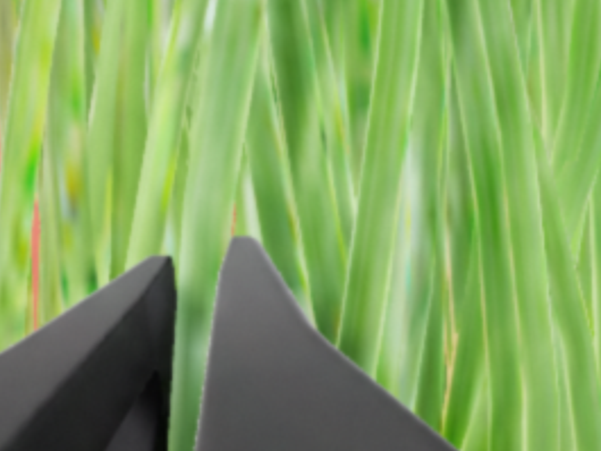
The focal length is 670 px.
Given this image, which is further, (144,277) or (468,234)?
(468,234)

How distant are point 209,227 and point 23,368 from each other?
0.034 meters

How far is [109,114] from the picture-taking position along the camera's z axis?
10.0cm

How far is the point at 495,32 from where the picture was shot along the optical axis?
81 millimetres

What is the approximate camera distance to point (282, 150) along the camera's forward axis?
92 mm

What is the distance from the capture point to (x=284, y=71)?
0.088 metres

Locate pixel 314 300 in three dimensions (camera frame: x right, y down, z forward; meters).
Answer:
(0.002, 0.010, 0.089)

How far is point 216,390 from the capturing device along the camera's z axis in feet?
0.123

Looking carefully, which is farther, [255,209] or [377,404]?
[255,209]

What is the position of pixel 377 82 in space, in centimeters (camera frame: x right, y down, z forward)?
(0.9, -1.6, 7.8)

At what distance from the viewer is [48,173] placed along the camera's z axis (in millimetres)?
102

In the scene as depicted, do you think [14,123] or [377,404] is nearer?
[377,404]

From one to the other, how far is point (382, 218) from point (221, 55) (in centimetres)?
2.7

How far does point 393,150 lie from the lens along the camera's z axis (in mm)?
77

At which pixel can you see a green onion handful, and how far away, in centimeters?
[57, 89], 9.7 centimeters

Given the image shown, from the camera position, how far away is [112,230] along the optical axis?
9.9 centimetres
